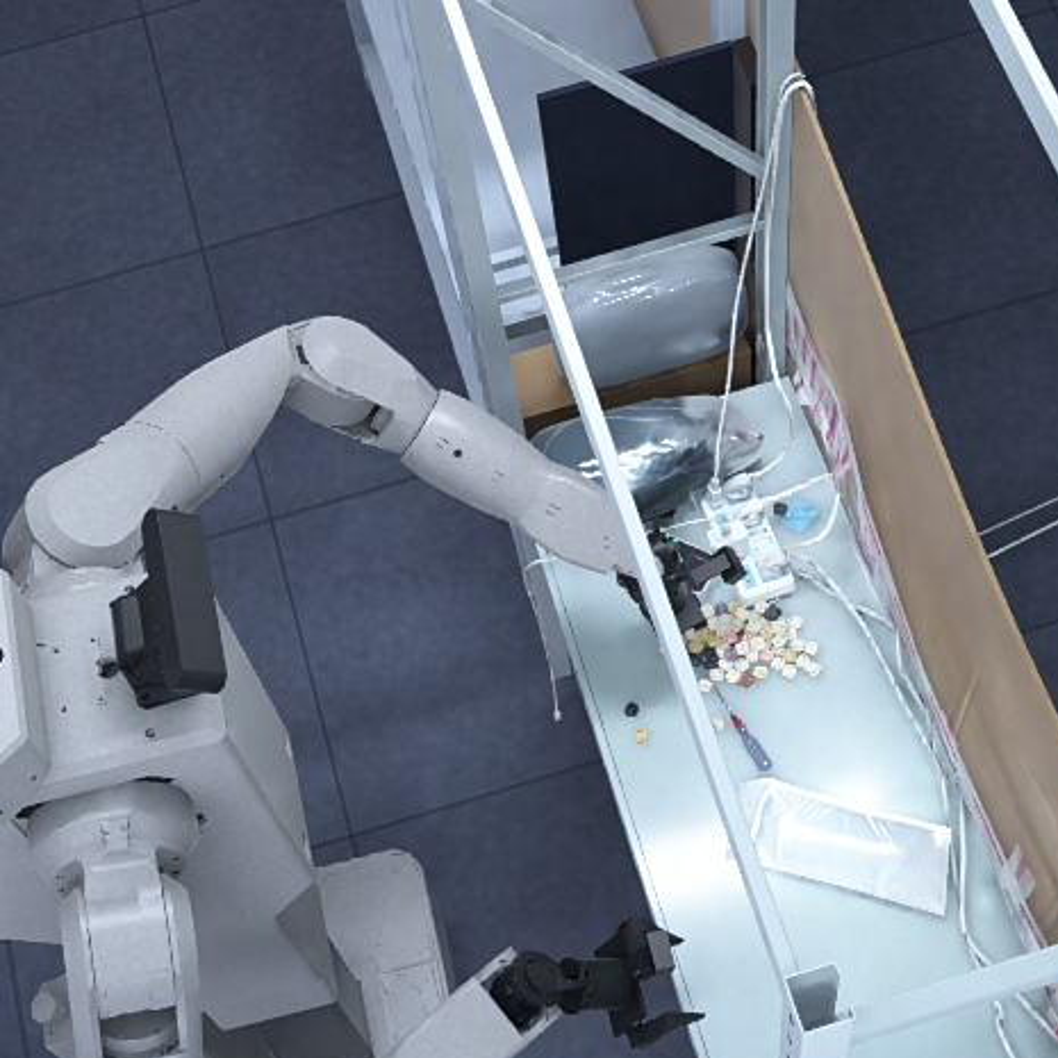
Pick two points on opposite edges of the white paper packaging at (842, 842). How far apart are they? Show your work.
Actual size ≈ 10.1 cm
Edges: (832, 882), (853, 805)
Apparent size = √((853 − 832)² + (882 − 805)²) = 80 px
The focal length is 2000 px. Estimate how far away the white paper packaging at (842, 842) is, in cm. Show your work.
Depth = focal length × actual size / apparent size = 2000 × 10.1 / 80 = 252.5 cm
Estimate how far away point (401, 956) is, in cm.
298.6
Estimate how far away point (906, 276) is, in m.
3.76
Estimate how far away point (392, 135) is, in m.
3.83
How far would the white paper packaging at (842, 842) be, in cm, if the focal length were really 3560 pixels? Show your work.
Depth = focal length × actual size / apparent size = 3560 × 10.1 / 80 = 449.4 cm
